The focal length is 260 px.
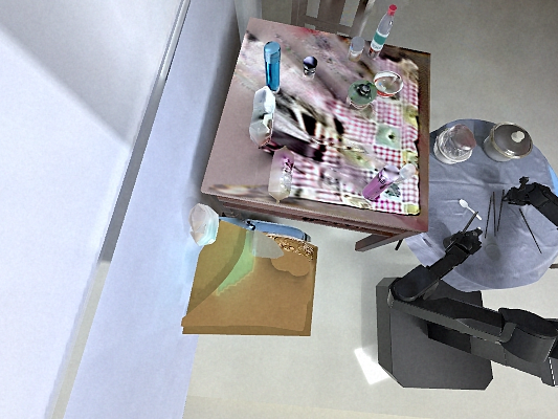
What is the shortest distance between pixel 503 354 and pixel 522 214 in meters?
0.757

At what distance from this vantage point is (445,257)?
96.5cm

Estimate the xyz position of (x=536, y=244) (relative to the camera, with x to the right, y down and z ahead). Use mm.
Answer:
(1348, 181, 1237)

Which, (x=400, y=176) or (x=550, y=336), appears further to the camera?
(x=400, y=176)

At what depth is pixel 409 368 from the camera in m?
1.421

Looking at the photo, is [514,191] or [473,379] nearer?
[514,191]

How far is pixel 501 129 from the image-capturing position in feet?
4.224

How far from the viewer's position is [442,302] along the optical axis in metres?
0.842

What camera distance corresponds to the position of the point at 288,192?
1.011m

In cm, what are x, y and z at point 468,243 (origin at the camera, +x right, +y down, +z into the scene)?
(79.5, 14.0, 100.9)

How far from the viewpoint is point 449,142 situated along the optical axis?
1.234 meters

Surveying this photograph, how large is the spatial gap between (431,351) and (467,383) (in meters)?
0.254

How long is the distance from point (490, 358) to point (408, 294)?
0.579m

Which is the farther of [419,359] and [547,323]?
[419,359]

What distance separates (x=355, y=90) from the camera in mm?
1136

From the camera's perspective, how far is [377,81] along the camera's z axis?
1211 millimetres

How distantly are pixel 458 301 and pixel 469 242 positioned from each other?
31.0 cm

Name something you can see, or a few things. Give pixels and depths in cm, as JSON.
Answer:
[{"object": "blue flask", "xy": [273, 65], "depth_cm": 105.3}, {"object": "white bag", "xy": [262, 126], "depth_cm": 105.0}, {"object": "pot lid", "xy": [519, 142], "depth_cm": 125.7}, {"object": "purple bottle", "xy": [381, 182], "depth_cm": 90.8}]
